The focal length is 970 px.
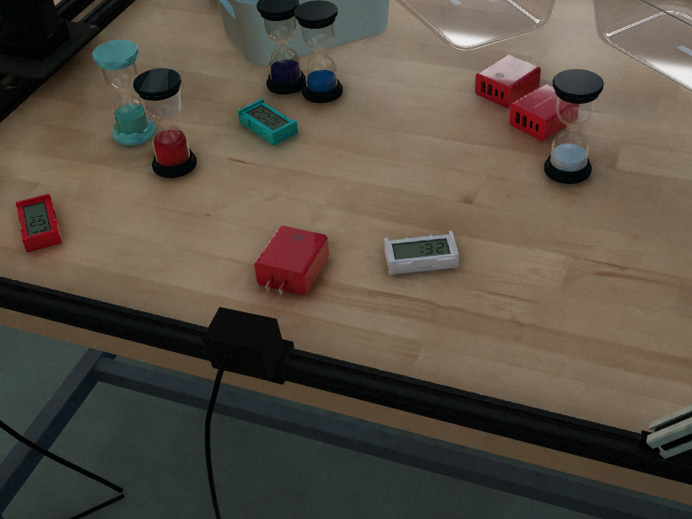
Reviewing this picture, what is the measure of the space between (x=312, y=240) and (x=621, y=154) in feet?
1.12

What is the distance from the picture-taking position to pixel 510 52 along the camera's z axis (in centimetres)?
113.8

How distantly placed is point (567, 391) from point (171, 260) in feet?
1.23

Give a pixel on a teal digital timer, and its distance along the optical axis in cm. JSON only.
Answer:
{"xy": [253, 114], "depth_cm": 104.4}

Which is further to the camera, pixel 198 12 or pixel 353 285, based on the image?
pixel 198 12

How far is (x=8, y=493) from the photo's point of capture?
1443 mm

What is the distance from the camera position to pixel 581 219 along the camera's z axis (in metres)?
0.91

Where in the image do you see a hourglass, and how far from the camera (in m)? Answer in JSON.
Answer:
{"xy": [561, 166], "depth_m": 0.941}

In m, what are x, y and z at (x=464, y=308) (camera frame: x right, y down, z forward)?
(0.101, 0.042, 0.827)

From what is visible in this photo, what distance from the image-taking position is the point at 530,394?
75.3 centimetres

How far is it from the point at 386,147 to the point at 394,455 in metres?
0.60

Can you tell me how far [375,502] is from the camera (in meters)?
1.58

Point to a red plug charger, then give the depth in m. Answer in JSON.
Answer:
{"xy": [294, 251], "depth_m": 0.852}

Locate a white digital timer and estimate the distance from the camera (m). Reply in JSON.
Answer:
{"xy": [399, 253], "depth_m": 0.863}

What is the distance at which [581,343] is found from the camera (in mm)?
789

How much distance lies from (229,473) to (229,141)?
784mm

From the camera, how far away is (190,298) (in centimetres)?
85.5

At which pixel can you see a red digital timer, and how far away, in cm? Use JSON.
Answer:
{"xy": [40, 215], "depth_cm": 93.3}

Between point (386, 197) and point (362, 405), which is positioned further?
point (386, 197)

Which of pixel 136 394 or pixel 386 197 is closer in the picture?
pixel 386 197

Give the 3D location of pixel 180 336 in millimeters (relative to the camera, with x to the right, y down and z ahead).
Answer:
(-136, 63, 793)

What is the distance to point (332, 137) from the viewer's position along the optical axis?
1.03 m
